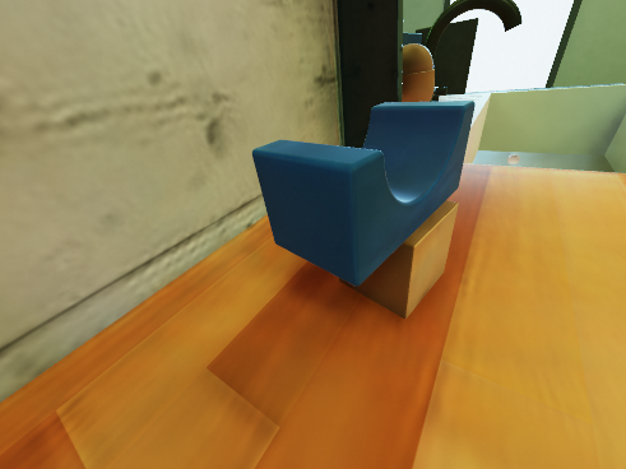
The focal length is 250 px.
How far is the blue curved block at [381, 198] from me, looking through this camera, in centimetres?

around 5.1 cm

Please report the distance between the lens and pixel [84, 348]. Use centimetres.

around 9.0 cm

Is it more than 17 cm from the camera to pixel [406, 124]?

no

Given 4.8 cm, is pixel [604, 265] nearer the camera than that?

no

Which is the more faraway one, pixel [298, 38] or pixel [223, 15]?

pixel [298, 38]

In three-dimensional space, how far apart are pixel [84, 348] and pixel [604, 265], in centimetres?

around 19.0 cm

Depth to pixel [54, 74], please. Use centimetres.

around 7.2 cm

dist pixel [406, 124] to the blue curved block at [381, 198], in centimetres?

around 4.3 cm

